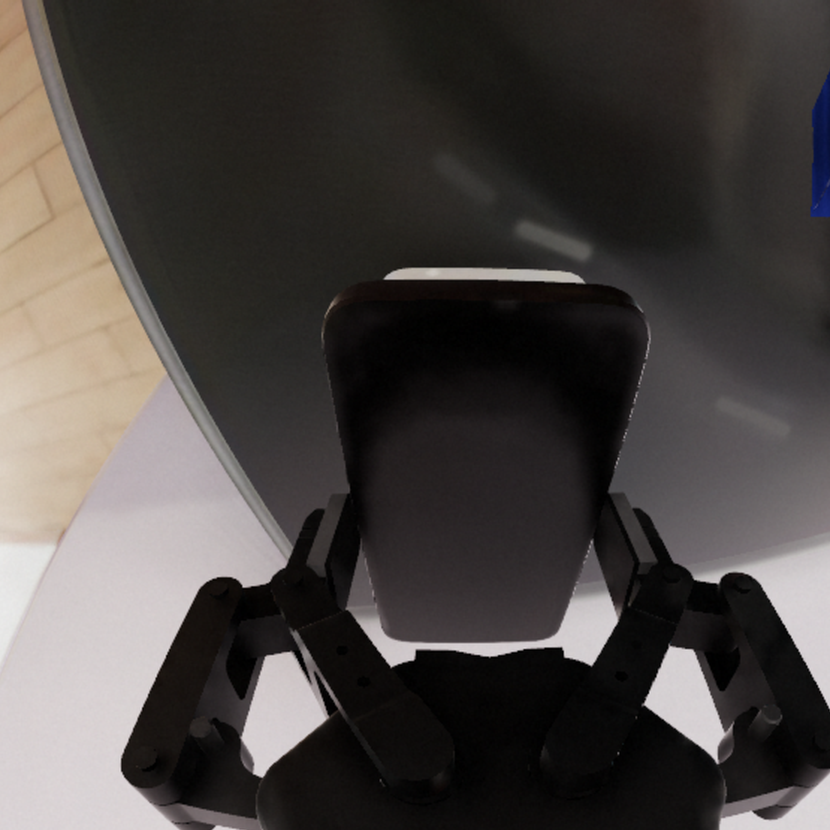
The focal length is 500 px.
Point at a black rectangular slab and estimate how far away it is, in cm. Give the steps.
Position in the image: (437, 423)
Edge pixels: (343, 461), (617, 461)
Size in pixels = 617 − 343 = 274 px
Actual size ≈ 7.7 cm
Distance = focal length × actual size ÷ size in pixels = 500 × 7.7 ÷ 274 = 14.1 cm
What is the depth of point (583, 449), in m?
0.134
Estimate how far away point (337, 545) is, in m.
0.129
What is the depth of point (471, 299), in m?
0.106
